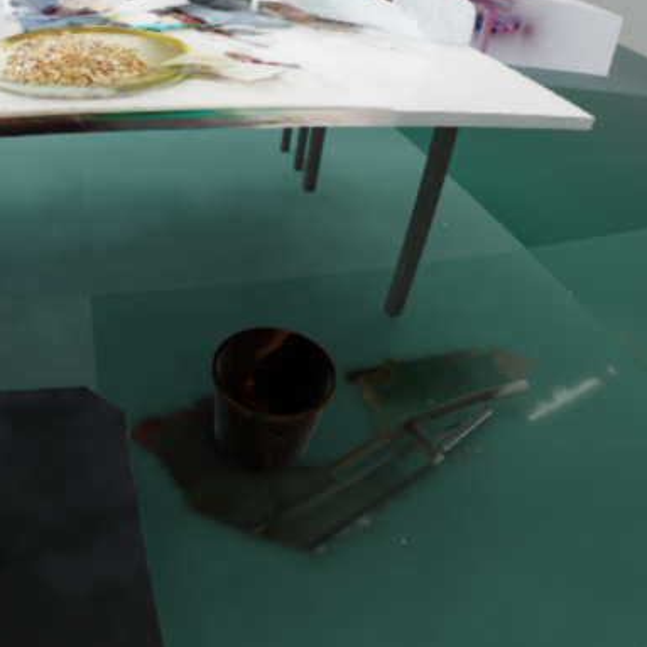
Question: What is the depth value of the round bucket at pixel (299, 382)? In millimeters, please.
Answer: 1205 millimetres.

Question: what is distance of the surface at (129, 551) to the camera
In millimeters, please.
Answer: 704 millimetres.

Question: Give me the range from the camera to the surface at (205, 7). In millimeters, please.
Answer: 1043 millimetres.

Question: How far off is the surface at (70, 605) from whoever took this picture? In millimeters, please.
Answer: 622 millimetres.

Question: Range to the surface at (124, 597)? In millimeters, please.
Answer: 654 millimetres.

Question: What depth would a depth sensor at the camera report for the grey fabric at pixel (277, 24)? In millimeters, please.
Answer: 1009 millimetres.

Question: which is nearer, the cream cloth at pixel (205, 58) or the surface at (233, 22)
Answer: The cream cloth at pixel (205, 58).

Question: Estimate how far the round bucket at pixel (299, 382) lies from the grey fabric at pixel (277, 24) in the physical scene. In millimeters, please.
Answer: 753 millimetres.

